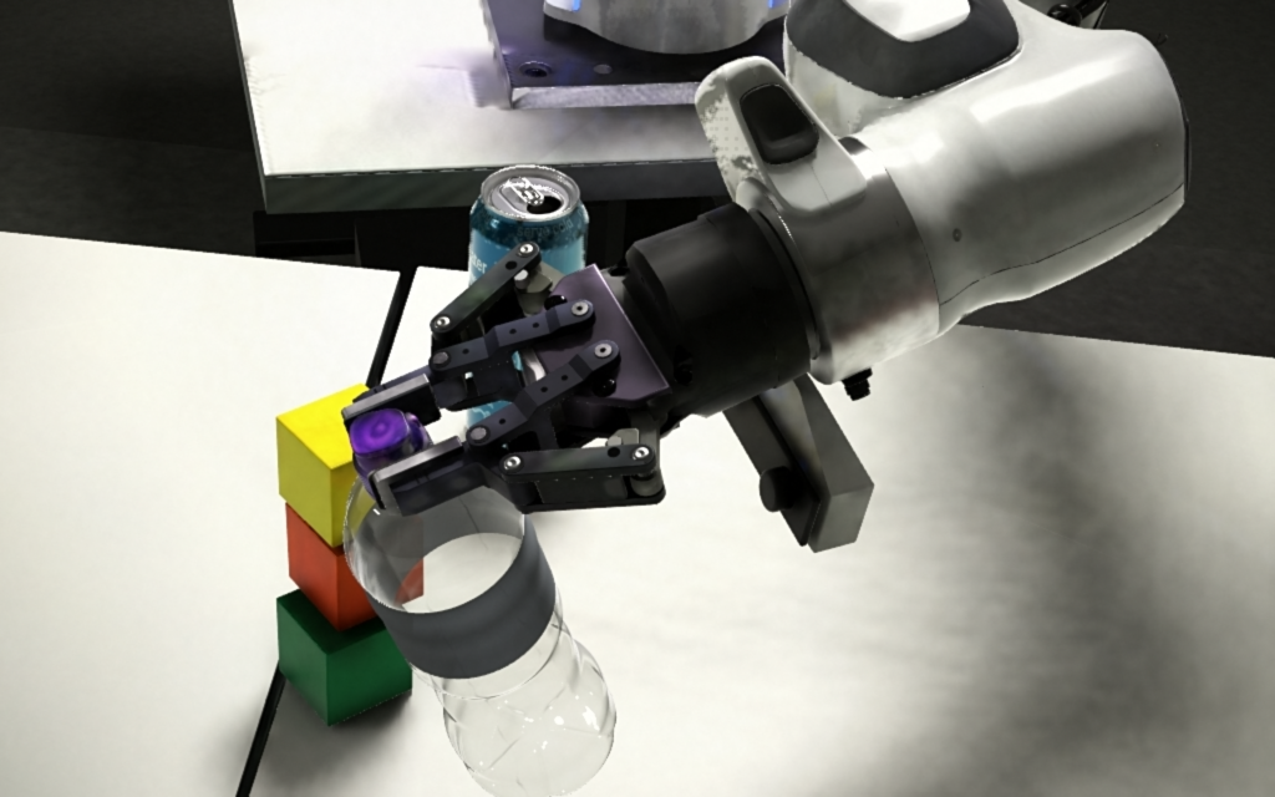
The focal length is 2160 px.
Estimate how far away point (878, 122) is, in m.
0.856
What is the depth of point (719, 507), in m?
1.237
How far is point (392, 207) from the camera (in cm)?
149.8
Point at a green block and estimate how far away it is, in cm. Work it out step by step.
Pixel: (344, 680)
Edges: (297, 589), (369, 708)
Size in the image = √((369 - 297)² + (708 - 589)²) = 139 px
Physical size ≈ 7.0 cm
Distance = focal length · physical size / size in the image = 2160 · 7.0 / 139 = 108.8 cm
